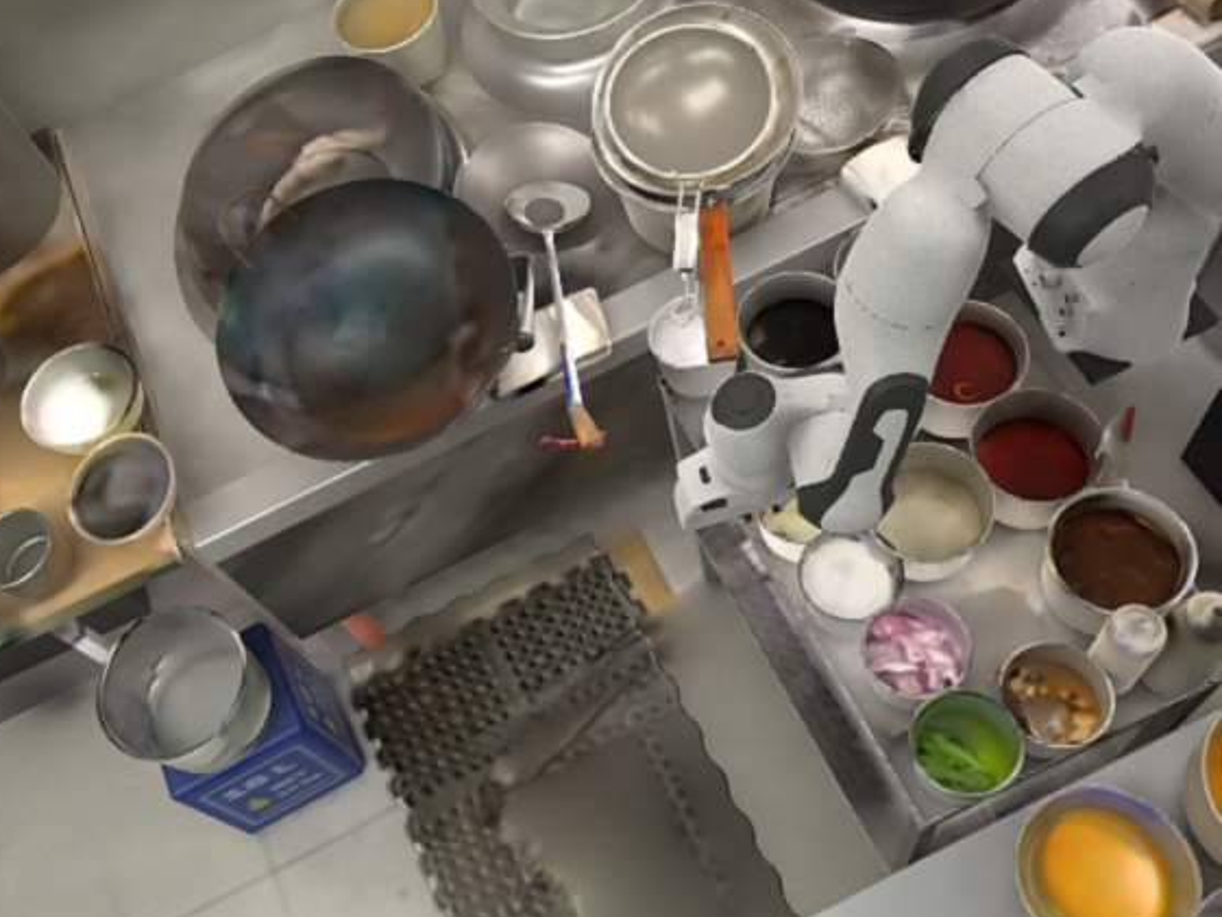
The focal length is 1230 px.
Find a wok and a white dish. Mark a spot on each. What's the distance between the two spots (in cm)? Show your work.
Wok: pixel (360, 343), depth ~ 181.4 cm
White dish: pixel (90, 377), depth ~ 193.3 cm
Offset across the image ~ 44.4 cm
Depth offset = 193.3 - 181.4 = 11.9 cm
Total distance = sqrt(offset across the image**2 + depth offset**2) = sqrt(44.4**2 + 11.9**2) = 46.0 cm
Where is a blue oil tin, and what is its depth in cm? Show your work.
Location: (316, 739)
Edge pixels: (227, 825), (319, 671)
Span in the image = sqrt((319 - 227)**2 + (825 - 671)**2) = 179 px
Physical span ~ 32.9 cm
Depth = focal length * physical span / span in the image = 1230 * 32.9 / 179 = 226.1 cm
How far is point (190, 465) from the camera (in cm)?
190.0
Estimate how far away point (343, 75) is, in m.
2.001
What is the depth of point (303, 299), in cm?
181.4
